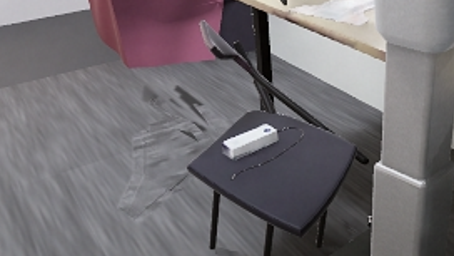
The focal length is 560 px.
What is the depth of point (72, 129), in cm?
262.7
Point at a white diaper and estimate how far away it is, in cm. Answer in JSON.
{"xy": [343, 9], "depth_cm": 146.8}
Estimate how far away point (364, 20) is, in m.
1.395
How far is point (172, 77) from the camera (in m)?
3.128
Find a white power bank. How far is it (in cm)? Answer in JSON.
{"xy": [249, 138], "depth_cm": 152.4}
